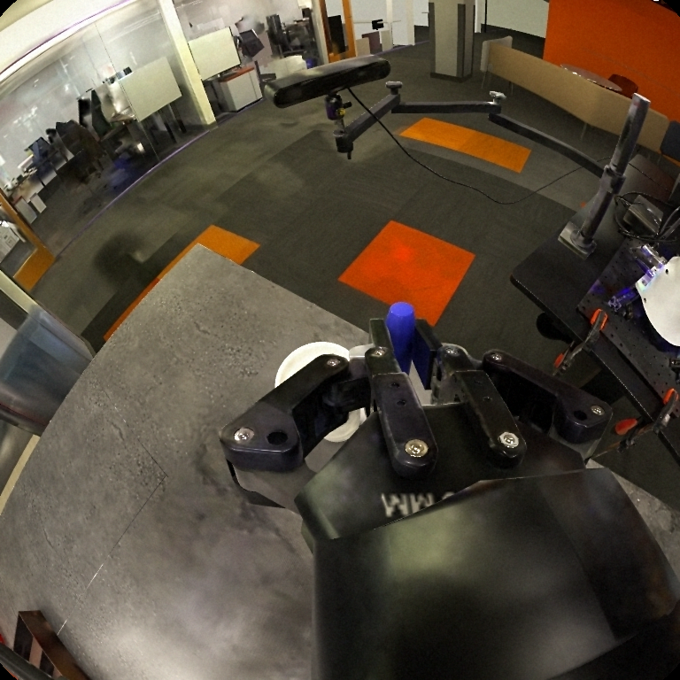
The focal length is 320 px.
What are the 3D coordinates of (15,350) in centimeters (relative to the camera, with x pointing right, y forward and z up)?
(-164.9, 105.1, -5.2)

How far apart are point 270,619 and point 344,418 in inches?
15.85

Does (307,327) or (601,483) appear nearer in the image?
(601,483)

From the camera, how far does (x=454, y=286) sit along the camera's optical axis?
1.720 meters

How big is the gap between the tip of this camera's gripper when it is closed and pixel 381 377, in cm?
7.3

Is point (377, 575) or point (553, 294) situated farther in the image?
point (553, 294)

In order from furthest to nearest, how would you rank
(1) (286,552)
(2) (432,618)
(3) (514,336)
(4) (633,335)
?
(3) (514,336) > (4) (633,335) > (1) (286,552) > (2) (432,618)

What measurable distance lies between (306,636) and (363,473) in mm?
424

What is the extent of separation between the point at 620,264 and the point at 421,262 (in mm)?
1362

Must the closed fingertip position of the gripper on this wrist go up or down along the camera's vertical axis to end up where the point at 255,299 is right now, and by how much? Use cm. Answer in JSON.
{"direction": "up", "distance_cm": 7.2}

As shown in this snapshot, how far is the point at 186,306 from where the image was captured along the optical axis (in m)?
0.596

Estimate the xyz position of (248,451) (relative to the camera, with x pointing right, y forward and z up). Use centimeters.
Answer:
(-2.4, 8.0, -2.9)

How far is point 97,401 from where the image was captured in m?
0.514

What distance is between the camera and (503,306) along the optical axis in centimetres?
161.7

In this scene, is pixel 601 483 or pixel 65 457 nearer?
pixel 601 483

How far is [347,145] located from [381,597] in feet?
1.632

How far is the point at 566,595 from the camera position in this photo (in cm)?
2.3

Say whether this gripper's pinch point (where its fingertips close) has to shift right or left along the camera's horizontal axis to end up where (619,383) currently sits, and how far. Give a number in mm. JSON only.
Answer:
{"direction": "right", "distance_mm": 458}

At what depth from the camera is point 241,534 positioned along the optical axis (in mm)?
380

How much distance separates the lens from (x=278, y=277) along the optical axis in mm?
1912

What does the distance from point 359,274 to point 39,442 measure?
66.37 inches

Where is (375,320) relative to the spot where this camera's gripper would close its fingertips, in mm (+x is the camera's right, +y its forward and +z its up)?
(-12, -9, 7)

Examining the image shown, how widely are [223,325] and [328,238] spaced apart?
63.18 inches

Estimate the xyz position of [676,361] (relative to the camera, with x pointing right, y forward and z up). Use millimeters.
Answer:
(640, 373, -41)

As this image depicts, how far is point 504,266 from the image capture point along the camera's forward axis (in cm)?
175.4

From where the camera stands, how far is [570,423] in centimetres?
8.3

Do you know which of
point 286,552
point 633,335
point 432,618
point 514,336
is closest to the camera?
point 432,618
